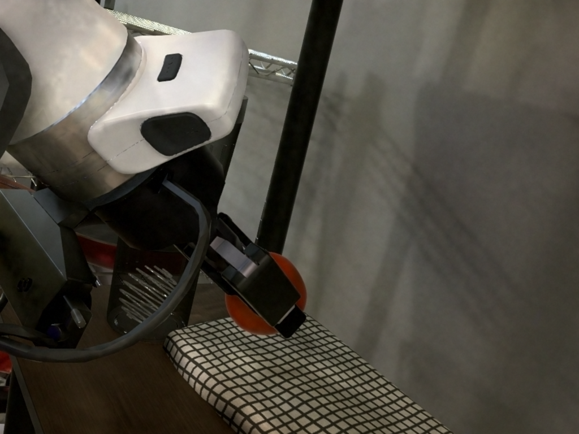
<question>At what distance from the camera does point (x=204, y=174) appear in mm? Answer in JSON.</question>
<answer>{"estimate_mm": 362}</answer>
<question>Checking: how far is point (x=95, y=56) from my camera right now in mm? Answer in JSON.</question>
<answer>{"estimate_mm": 296}</answer>
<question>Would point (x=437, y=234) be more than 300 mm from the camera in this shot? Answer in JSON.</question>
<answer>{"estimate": true}</answer>
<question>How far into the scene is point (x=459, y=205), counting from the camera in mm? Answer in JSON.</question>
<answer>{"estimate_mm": 638}</answer>
